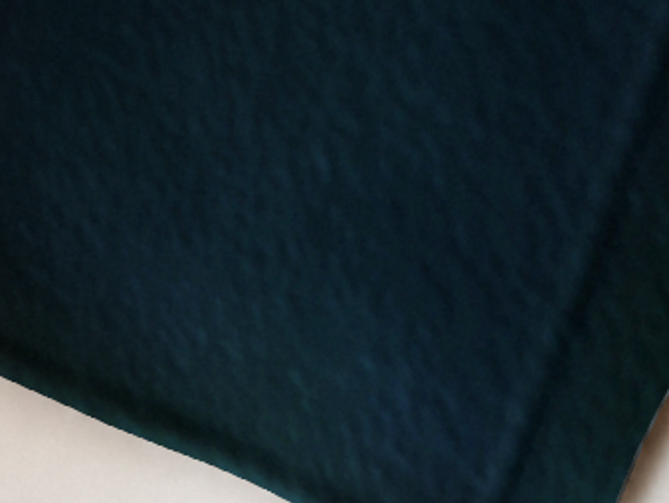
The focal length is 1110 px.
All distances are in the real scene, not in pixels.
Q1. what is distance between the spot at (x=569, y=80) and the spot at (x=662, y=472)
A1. It comes to 65 mm.

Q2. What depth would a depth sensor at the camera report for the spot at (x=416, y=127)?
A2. Maybe 186 mm.

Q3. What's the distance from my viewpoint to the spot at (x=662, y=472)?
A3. Somewhere near 181 mm.

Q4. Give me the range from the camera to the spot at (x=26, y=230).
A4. Roughly 218 mm from the viewpoint.

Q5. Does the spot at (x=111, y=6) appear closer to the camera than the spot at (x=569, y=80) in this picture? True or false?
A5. False

